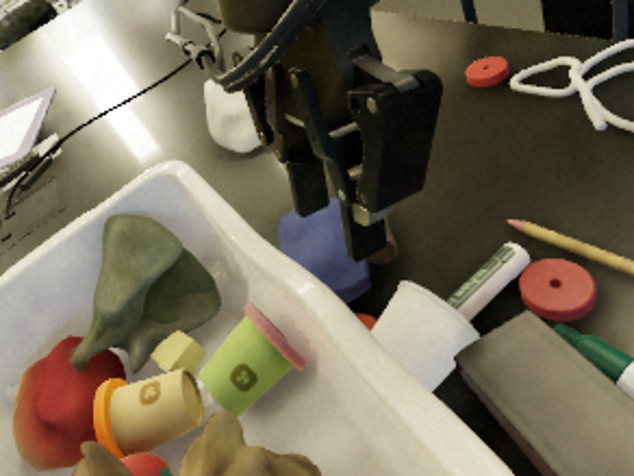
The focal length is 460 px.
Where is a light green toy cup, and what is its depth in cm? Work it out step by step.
Location: (235, 377)
Opposite edges: (213, 397), (269, 341)
Span in pixels = √((269 − 213)² + (397 − 341)²) = 79 px
True span ≈ 4.8 cm
Distance from the camera = focal length × true span ÷ span in pixels = 460 × 4.8 ÷ 79 = 27.9 cm
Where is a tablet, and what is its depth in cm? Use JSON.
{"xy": [18, 122], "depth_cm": 104.8}
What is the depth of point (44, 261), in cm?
36.8
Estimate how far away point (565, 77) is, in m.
0.401
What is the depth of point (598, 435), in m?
0.193
